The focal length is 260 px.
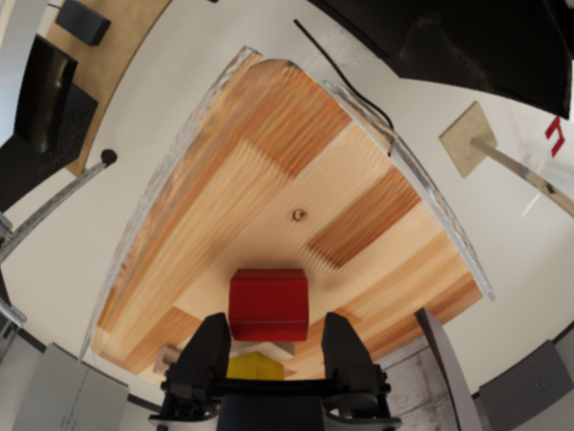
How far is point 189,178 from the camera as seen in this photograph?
0.12 metres

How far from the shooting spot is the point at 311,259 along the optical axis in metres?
0.15

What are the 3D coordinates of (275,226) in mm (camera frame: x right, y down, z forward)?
(-6, 6, 134)

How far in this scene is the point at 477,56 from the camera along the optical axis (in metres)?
0.21

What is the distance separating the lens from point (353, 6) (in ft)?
1.12

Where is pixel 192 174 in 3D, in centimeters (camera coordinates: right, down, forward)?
(-4.6, -2.0, 11.7)

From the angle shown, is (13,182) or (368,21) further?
(368,21)

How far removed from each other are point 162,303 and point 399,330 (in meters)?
0.20

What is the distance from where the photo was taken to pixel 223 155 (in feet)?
0.37

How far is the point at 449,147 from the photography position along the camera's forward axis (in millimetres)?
631

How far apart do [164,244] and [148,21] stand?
462 millimetres

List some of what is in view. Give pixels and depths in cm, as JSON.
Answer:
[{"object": "red hexagonal prism", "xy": [258, 291], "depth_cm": 12.5}]

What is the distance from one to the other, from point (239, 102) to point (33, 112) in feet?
0.41

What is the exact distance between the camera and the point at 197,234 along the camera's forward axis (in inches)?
5.36

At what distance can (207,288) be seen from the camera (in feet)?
0.53

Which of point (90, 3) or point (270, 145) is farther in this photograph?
point (90, 3)

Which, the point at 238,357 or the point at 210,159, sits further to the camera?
the point at 238,357

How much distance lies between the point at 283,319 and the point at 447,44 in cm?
37.9
